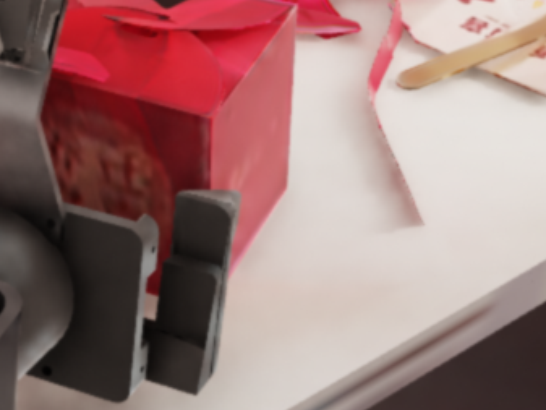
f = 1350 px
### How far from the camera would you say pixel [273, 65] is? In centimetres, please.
Pixel [273, 65] sits about 52.9 cm away.

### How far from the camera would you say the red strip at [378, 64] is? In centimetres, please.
The red strip at [378, 64] sits about 67.1 cm away.

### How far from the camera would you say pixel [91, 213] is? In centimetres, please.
Pixel [91, 213] sits about 42.8 cm away.

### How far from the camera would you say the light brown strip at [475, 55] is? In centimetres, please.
The light brown strip at [475, 55] sits about 68.1 cm away.

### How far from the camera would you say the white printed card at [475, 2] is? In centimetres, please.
The white printed card at [475, 2] sits about 72.4 cm away.

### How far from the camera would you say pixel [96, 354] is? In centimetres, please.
Pixel [96, 354] sits about 44.3 cm away.

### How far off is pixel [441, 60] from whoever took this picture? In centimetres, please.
The camera is 67.9 cm from pixel [441, 60].

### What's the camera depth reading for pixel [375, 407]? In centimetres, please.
Close to 154.8 cm.

